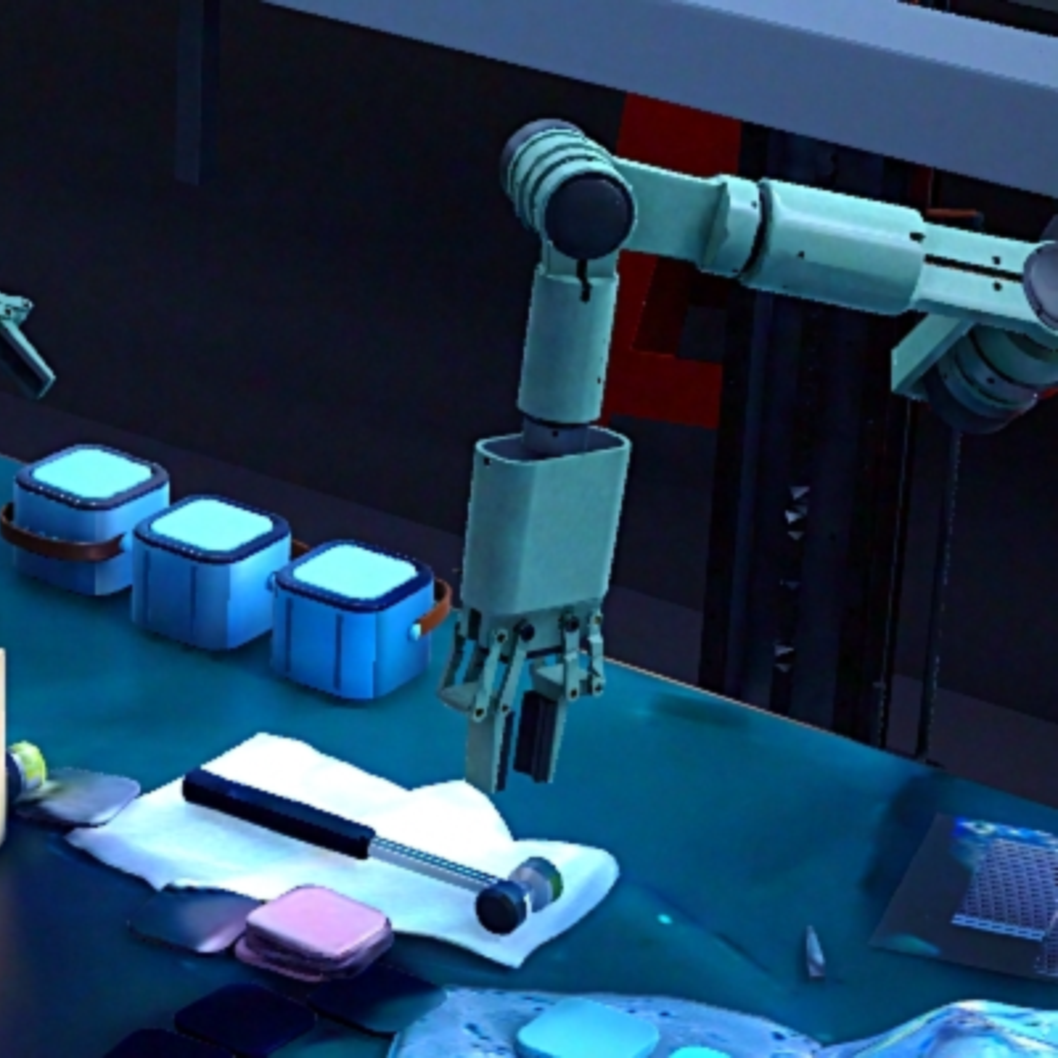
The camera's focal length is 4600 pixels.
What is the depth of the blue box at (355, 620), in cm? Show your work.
True size ≈ 11.0 cm
Opposite edges: (272, 593), (430, 646)
Size in pixels = √((430 - 272)² + (646 - 593)²) = 167 px
Distance = focal length · true size / size in pixels = 4600 · 11.0 / 167 = 303.0 cm
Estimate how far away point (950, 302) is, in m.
2.63
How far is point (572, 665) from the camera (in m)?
2.65
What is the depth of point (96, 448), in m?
3.13
